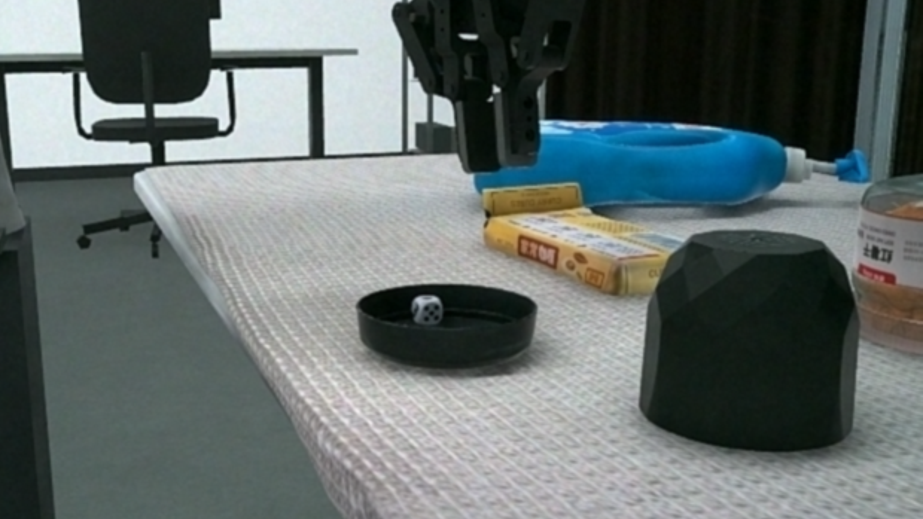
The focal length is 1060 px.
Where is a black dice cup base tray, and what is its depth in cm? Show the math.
Location: (511, 324)
Opposite edges: (359, 326), (535, 326)
Size in pixels = 535 - 359 = 176 px
Real size ~ 7.6 cm
Depth = focal length * real size / size in pixels = 1060 * 7.6 / 176 = 45.8 cm
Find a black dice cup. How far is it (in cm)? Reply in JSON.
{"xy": [740, 320], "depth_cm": 35.2}
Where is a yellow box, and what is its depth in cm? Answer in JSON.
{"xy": [545, 223], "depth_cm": 67.0}
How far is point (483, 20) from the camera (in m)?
0.52
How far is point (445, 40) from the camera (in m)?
0.54
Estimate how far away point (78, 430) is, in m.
2.25
